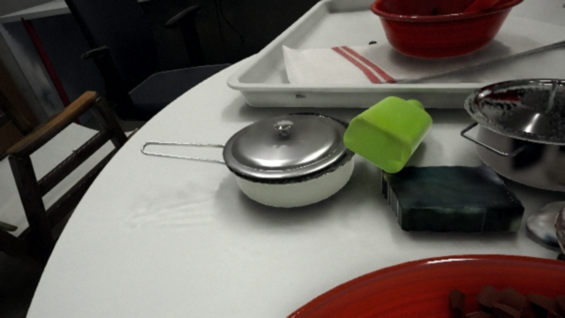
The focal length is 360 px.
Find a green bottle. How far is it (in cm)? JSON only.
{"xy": [383, 146], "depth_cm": 22.4}
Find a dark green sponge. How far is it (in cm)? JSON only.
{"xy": [446, 200], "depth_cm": 20.5}
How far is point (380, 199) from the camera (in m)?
0.243
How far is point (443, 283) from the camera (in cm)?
15.7
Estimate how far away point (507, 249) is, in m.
0.194
